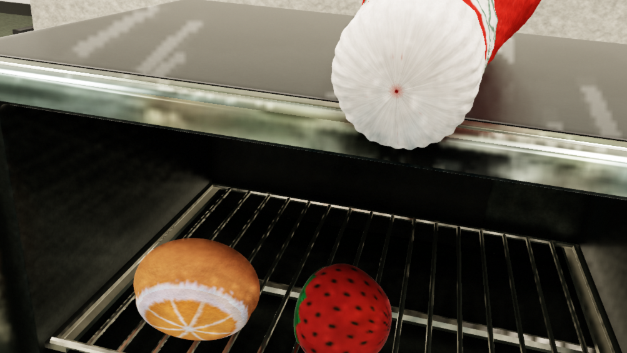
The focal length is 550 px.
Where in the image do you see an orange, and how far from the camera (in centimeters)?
(212, 283), 23.0 centimeters

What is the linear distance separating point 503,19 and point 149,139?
0.736ft

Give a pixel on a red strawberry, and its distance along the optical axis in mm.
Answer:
[326, 307], 234 mm

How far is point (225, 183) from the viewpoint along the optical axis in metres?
0.431

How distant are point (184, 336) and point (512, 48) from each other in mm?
219

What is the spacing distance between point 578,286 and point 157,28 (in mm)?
281

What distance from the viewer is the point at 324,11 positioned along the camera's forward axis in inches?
20.25

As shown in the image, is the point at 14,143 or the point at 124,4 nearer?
the point at 14,143

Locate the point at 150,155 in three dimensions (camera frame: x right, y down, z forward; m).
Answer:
(-0.097, -0.013, 0.329)

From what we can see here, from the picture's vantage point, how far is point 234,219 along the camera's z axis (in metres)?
0.428

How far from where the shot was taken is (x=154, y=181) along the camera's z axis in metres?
0.339

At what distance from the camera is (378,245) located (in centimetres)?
40.8

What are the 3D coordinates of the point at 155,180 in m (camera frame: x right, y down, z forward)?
(-0.098, 0.003, 0.341)

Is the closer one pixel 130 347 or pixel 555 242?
pixel 130 347

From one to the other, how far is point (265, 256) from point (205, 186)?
0.080 meters

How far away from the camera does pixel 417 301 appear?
13.71 inches

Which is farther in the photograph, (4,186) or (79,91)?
(4,186)

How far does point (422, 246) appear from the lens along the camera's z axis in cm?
41.1

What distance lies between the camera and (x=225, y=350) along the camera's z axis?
25.6 centimetres
